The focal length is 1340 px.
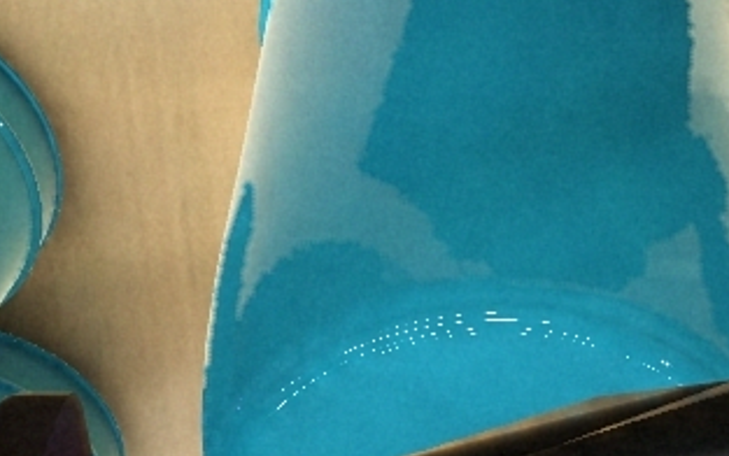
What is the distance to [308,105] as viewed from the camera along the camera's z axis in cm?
13.4

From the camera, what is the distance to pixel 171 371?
325 mm

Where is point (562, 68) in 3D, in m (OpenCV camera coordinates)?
(0.018, -0.015, 0.125)

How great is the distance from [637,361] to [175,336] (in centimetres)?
22.7

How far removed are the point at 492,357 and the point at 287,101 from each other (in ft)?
0.152

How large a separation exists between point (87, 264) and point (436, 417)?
0.214m

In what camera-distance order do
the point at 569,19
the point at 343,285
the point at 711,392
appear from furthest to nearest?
the point at 569,19 > the point at 343,285 > the point at 711,392

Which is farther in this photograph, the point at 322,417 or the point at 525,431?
the point at 322,417

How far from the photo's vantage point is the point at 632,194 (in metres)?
0.112

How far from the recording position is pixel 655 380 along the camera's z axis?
103mm

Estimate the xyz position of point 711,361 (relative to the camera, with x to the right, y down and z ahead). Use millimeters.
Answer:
(27, 11, 104)

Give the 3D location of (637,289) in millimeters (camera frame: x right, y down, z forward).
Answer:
(21, 5, 104)

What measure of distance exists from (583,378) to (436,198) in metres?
0.019

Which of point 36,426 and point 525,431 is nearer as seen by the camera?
point 525,431

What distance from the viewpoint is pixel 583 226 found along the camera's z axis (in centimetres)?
10.7

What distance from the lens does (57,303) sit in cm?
31.7

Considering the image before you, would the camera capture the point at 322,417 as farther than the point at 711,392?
Yes

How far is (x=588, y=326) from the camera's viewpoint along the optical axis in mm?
102

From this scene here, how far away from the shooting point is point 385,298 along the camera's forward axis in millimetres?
104

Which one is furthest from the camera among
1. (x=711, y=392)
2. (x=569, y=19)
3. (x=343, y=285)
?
(x=569, y=19)

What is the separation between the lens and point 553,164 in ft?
0.369
